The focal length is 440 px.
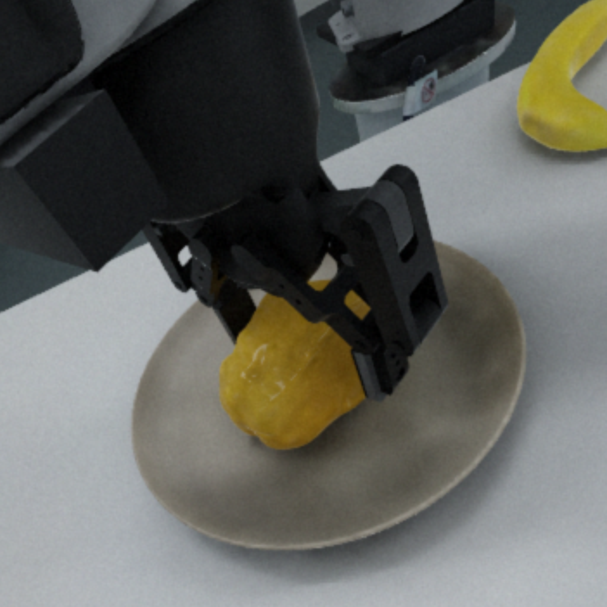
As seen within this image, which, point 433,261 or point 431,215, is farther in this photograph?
point 431,215

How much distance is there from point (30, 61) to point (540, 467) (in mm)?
227

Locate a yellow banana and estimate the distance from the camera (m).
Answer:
(545, 108), 0.371 m

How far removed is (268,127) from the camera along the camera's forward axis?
14.6 centimetres

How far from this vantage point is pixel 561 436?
0.696 ft

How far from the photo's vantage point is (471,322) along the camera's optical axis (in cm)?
26.6

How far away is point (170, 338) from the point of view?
0.314 metres

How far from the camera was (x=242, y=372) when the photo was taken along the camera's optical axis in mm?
225

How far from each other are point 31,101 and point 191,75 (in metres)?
0.043

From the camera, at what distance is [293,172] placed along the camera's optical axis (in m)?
0.156

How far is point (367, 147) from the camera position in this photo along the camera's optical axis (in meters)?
0.480

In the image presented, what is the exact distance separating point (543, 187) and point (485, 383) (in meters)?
0.173

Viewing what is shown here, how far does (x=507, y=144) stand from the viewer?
1.330 ft

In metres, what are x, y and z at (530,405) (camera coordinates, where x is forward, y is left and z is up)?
(0.228, -0.106, -0.055)

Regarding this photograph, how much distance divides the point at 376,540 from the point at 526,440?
0.083 meters

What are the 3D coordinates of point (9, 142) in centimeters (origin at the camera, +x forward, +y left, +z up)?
(10.2, 6.7, 3.3)
